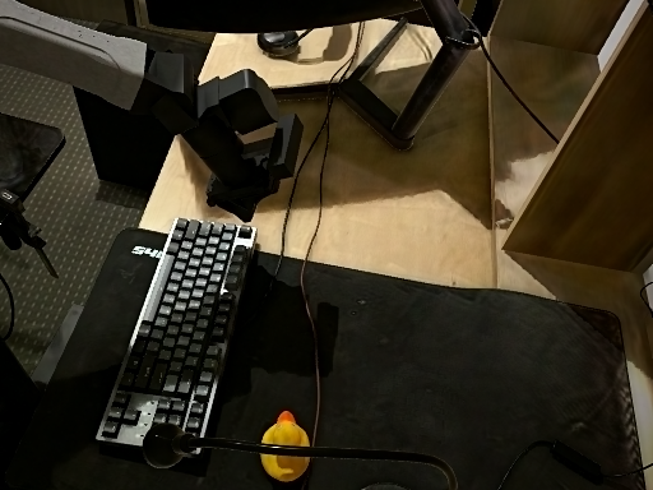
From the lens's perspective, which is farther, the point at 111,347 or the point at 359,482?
the point at 111,347

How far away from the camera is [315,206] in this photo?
3.379 feet

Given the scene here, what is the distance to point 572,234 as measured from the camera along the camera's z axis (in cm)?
94.3

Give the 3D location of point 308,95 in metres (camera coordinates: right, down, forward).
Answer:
(-0.036, -0.290, 1.173)

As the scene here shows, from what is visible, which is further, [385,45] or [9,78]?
[9,78]

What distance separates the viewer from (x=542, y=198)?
2.916 feet

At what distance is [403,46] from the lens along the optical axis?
1.320m

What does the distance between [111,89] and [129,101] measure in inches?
0.86

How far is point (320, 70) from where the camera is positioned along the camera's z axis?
1.241m

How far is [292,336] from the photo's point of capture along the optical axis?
0.878 meters

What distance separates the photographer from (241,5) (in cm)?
101.7

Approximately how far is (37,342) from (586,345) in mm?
1381

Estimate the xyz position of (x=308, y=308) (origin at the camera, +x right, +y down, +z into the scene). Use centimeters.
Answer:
(-2.7, 9.4, 90.2)

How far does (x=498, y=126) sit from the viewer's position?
3.847 feet

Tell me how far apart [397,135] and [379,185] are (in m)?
0.109

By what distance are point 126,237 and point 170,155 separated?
0.189 m

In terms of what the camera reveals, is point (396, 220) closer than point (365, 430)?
No
